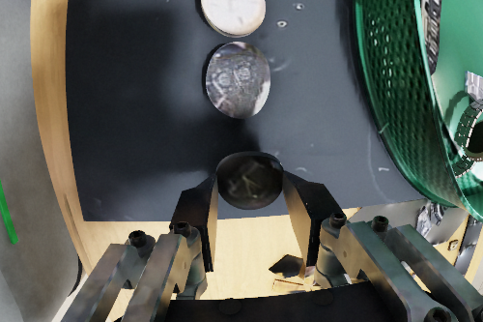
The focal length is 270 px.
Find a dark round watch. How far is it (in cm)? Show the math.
Pixel: (242, 187)
Edge pixels: (217, 180), (283, 180)
Span in the image = 283 - 217 = 66 px
Actual span ≈ 3.3 cm
Depth = focal length * actual span / span in the image = 270 * 3.3 / 66 = 13.5 cm
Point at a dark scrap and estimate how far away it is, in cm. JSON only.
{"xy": [290, 262], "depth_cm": 18.3}
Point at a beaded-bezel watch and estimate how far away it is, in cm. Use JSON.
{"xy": [477, 143], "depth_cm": 14.1}
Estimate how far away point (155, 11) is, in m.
0.134
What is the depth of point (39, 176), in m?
0.270
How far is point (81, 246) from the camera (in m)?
0.176
